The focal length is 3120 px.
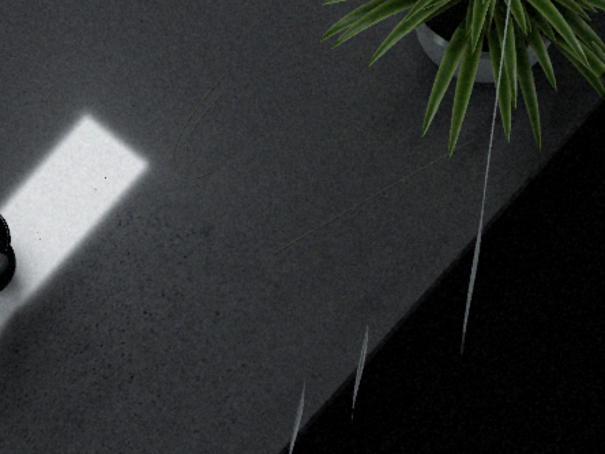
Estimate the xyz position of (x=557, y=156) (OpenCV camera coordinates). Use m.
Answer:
(0.334, -0.093, 4.076)

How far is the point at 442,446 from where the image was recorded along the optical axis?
4.44 metres

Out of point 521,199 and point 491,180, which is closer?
point 491,180

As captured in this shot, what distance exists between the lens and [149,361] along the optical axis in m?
3.60

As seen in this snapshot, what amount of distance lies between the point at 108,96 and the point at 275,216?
250 mm

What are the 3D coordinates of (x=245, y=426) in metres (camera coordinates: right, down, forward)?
(-0.065, 0.228, 3.581)

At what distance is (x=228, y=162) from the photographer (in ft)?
12.05

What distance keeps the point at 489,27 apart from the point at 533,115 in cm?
11.2

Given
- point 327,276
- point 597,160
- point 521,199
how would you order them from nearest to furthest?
point 327,276 < point 521,199 < point 597,160

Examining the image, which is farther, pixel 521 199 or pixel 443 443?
pixel 443 443

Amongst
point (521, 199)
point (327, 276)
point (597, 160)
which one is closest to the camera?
point (327, 276)

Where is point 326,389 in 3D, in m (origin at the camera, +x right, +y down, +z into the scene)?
(0.027, 0.187, 3.592)

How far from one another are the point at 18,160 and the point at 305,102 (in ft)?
1.14

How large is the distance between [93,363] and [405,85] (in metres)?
0.50

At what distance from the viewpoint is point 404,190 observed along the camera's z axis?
12.010ft

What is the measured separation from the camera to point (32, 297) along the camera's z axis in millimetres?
3629

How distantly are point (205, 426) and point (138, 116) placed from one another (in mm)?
385

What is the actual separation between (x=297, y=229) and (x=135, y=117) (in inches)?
9.34

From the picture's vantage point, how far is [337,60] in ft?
12.17

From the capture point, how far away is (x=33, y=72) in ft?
12.17

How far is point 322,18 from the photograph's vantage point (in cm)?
372.5

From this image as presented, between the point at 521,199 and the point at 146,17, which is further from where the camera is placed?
the point at 521,199

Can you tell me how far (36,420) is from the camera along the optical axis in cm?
358.6
